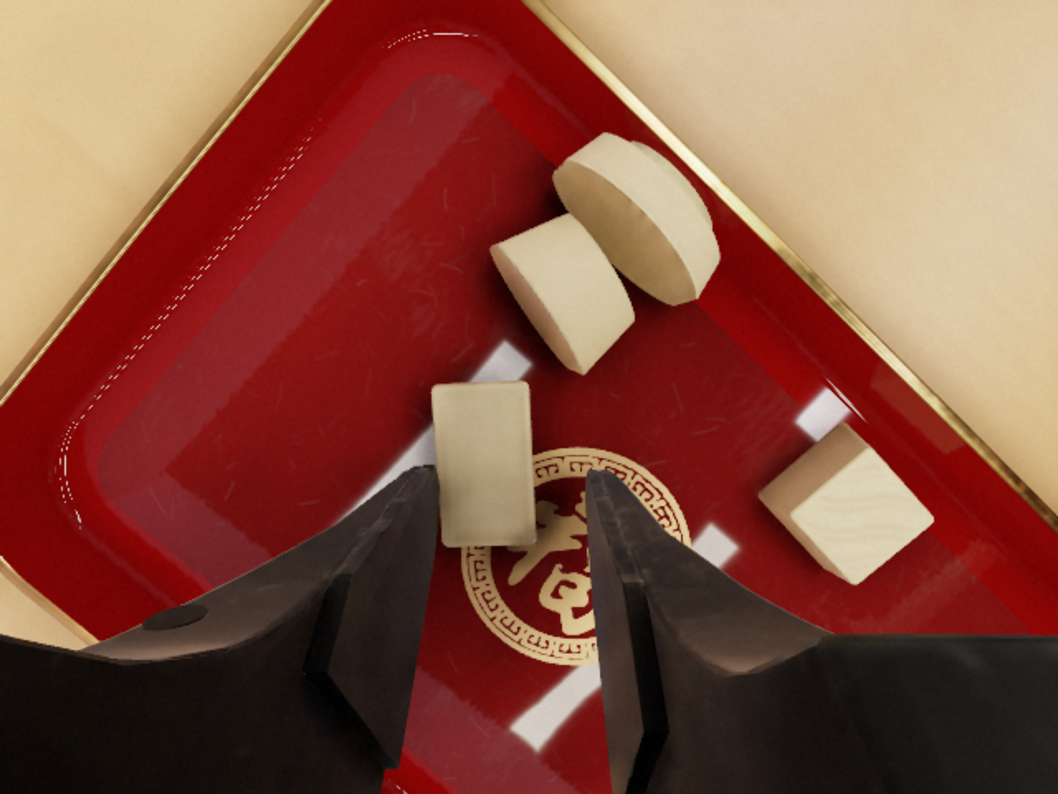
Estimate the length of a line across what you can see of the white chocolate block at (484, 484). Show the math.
True size ≈ 3.7 cm
Opposite edges: (480, 382), (487, 545)
Apparent size = √((487 − 480)² + (545 − 382)²) = 163 px
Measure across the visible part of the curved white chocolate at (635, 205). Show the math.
True size ≈ 3.6 cm
Opposite edges: (586, 145), (704, 288)
Apparent size = √((704 − 586)² + (288 − 145)²) = 185 px
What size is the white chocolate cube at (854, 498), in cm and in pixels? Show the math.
True size ≈ 2.7 cm
Opposite edges: (803, 545), (889, 468)
Apparent size = √((889 − 803)² + (545 − 468)²) = 115 px
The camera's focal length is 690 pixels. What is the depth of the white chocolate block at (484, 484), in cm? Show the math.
Depth = focal length × true size ÷ apparent size = 690 × 3.7 ÷ 163 = 15.7 cm
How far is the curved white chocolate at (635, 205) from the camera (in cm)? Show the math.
Depth = focal length × true size ÷ apparent size = 690 × 3.6 ÷ 185 = 13.4 cm
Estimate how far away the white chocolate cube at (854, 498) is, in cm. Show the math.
Depth = focal length × true size ÷ apparent size = 690 × 2.7 ÷ 115 = 16.2 cm
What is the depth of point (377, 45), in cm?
14.8
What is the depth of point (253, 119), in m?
0.139
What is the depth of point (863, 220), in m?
0.157
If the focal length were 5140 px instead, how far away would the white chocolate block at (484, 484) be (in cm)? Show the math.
Depth = focal length × true size ÷ apparent size = 5140 × 3.7 ÷ 163 = 116.7 cm
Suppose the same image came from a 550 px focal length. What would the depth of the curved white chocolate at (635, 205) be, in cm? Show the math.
Depth = focal length × true size ÷ apparent size = 550 × 3.6 ÷ 185 = 10.7 cm
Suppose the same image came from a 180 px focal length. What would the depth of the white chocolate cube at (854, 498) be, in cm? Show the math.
Depth = focal length × true size ÷ apparent size = 180 × 2.7 ÷ 115 = 4.2 cm
